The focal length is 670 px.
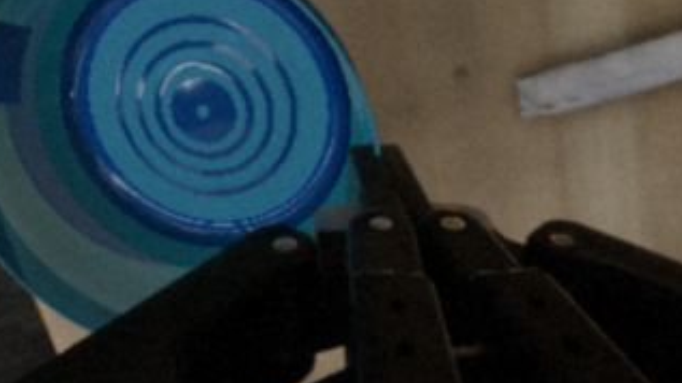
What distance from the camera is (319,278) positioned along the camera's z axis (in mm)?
117

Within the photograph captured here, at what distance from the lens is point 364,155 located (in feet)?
0.514

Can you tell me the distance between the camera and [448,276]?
0.114 meters

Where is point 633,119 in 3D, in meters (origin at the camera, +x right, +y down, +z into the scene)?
(0.115, -0.030, 0.278)

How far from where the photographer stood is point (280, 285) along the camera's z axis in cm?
11.0

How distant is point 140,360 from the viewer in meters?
0.088

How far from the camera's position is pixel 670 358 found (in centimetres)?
11.3

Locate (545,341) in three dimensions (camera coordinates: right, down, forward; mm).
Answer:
(26, 19, 91)

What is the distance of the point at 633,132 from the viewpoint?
28.0cm

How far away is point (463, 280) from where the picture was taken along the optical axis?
0.359ft

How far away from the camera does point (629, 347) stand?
0.126 metres
